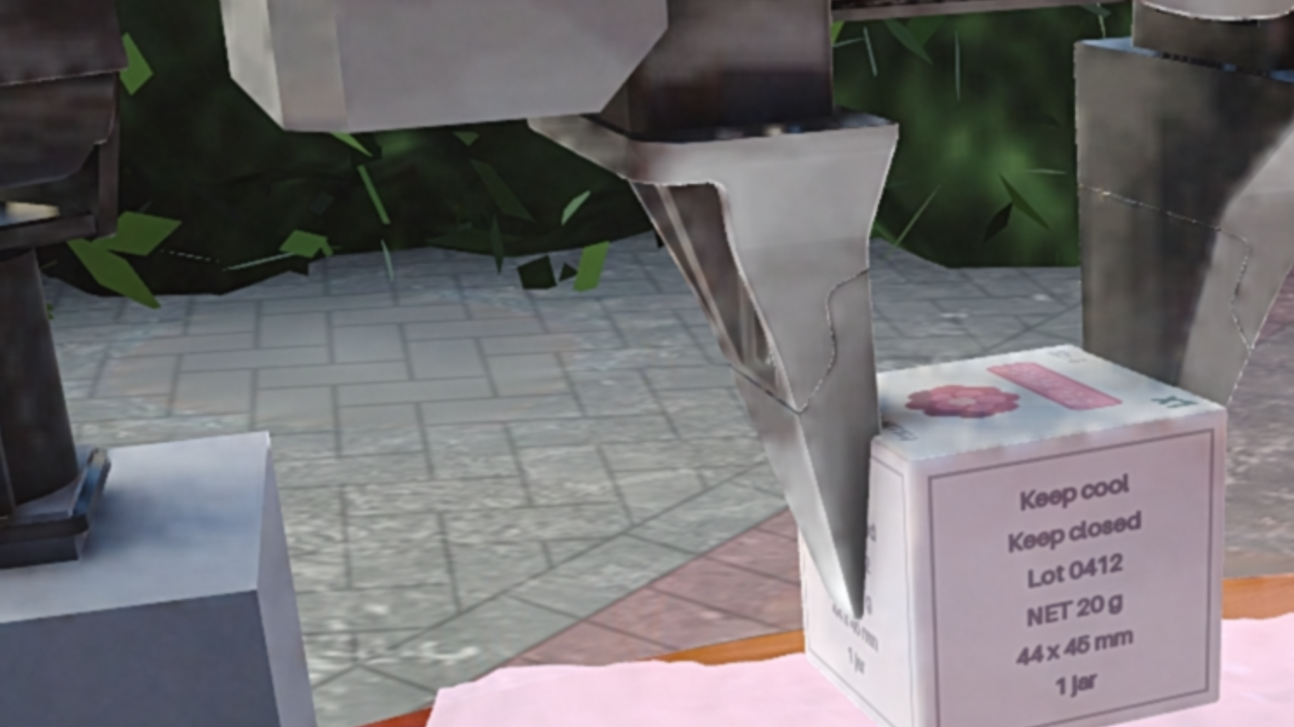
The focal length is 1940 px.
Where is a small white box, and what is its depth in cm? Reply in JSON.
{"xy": [994, 528], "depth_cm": 24.3}
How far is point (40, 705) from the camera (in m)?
0.416
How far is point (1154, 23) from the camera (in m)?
0.266
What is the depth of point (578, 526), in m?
2.073
